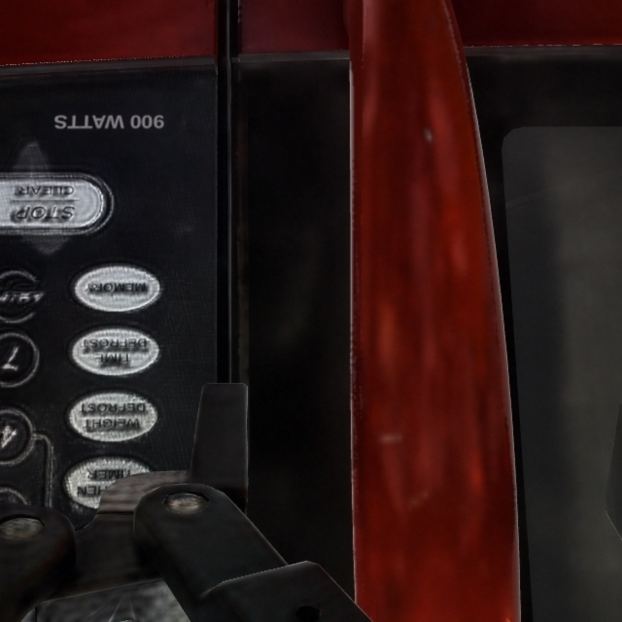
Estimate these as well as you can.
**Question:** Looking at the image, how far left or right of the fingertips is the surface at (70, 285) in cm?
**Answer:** left by 6.6cm

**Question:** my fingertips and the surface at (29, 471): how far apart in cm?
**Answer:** about 7.8cm

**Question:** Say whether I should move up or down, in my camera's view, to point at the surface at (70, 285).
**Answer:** up

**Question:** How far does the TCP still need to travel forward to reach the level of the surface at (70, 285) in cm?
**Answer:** about 4.2cm

